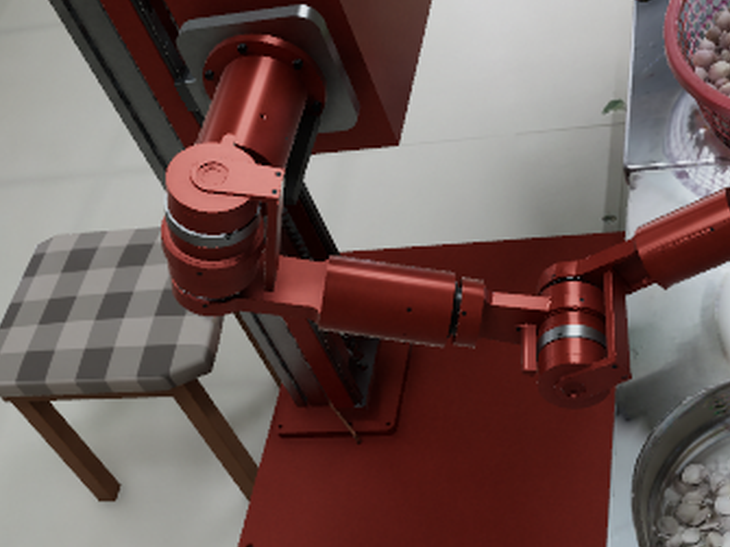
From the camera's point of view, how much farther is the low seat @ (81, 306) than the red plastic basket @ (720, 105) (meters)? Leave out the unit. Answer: 0.61
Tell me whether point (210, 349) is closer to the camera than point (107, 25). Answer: No
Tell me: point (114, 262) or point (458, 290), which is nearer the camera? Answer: point (458, 290)
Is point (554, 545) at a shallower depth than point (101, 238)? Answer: Yes
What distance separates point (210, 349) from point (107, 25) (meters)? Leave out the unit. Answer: 0.65
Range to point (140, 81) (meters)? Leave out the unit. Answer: 1.41
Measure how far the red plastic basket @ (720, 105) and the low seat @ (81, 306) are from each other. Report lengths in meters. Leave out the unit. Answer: 1.07
